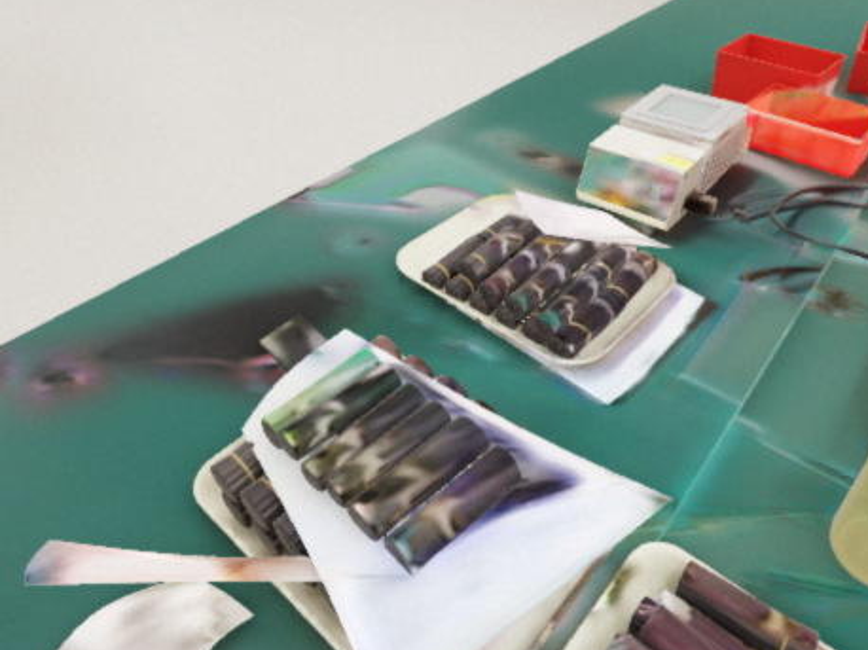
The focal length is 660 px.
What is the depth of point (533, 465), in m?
0.507
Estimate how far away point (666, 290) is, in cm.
75.4
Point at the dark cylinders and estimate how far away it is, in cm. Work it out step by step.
Location: (444, 450)
Edge pixels: (357, 526), (479, 425)
Size in pixels = √((479 − 357)² + (526 − 425)²) = 158 px
Real size ≈ 11.3 cm
Depth = focal length × real size / size in pixels = 660 × 11.3 / 158 = 47.2 cm
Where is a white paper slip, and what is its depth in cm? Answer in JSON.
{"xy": [162, 643], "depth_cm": 46.4}
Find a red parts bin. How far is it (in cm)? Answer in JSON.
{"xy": [817, 141], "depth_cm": 98.9}
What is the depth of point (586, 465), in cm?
50.8
